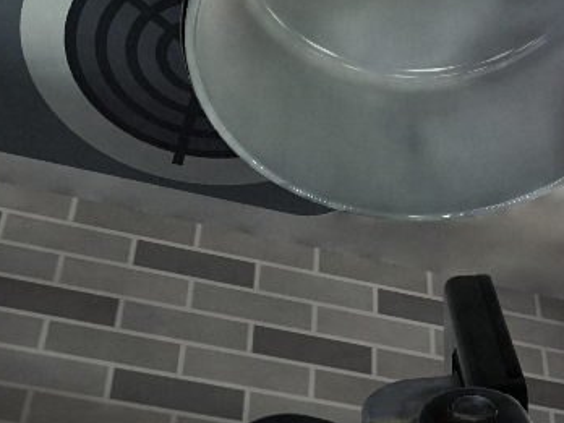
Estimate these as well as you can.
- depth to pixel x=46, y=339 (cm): 39
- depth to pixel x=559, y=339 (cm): 45
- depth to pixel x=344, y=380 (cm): 41
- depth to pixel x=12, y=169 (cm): 42
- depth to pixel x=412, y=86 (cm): 37
